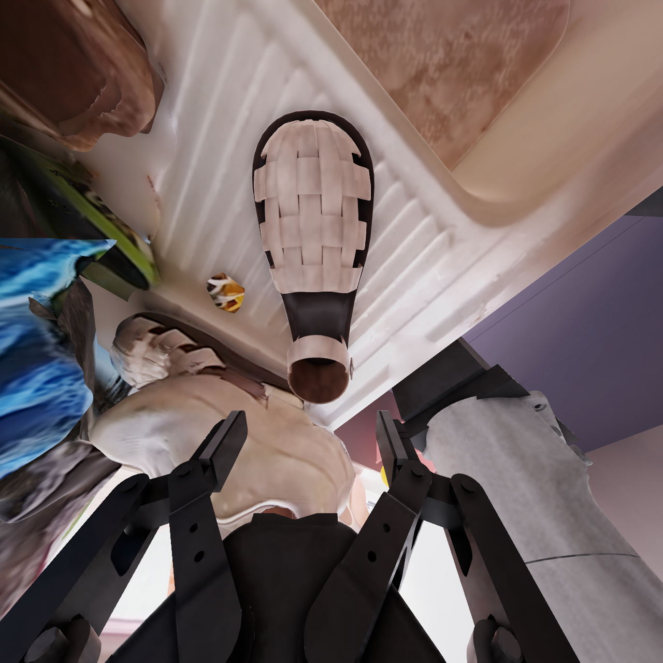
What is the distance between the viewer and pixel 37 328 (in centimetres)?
11.9

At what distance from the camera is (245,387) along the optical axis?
0.270 m

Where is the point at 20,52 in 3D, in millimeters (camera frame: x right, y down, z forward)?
(-160, -144, 107)

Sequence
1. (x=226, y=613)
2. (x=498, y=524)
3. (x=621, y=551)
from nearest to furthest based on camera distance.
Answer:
(x=226, y=613)
(x=498, y=524)
(x=621, y=551)

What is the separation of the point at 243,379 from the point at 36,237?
0.201m

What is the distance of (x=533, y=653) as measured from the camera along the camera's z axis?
0.048 m

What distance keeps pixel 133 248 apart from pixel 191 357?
0.111 m

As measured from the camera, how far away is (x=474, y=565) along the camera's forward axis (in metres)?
0.067

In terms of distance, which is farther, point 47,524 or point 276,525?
point 47,524

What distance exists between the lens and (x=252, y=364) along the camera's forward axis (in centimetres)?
26.1

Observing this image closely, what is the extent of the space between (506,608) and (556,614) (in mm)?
201

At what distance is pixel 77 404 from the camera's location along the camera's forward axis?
5.71 inches

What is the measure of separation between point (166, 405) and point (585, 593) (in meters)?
0.348

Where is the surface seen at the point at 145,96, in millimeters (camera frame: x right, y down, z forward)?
(-108, -136, 120)

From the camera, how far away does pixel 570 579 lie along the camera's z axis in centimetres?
15.3

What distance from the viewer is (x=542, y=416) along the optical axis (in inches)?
10.90

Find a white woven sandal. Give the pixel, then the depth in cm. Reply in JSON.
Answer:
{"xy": [312, 194], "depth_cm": 13.8}

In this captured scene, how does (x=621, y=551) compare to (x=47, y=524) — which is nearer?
(x=621, y=551)
